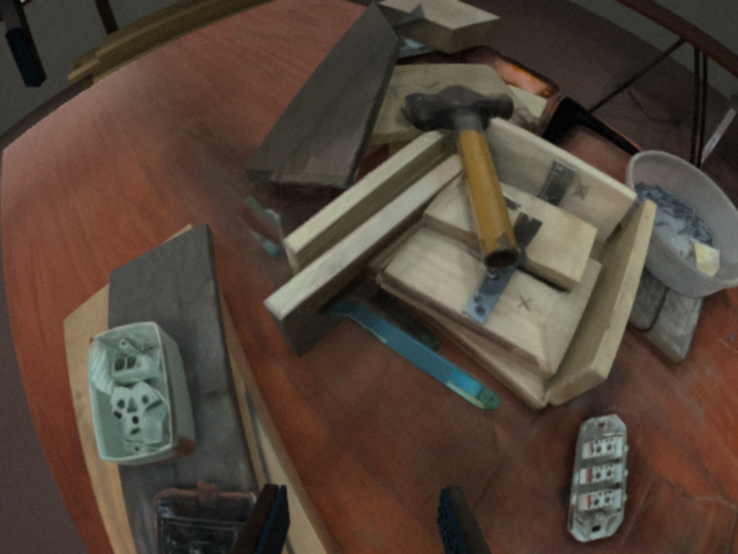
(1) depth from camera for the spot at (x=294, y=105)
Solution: Somewhere near 35.7 centimeters.
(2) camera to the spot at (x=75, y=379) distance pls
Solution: 23.5 centimeters.
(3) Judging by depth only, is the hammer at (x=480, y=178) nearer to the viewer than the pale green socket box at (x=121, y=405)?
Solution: Nope
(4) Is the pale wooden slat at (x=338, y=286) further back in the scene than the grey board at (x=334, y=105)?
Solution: Nope
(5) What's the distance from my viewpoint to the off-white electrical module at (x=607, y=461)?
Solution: 23.5 centimeters or so.
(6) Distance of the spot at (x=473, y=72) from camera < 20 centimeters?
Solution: Nope
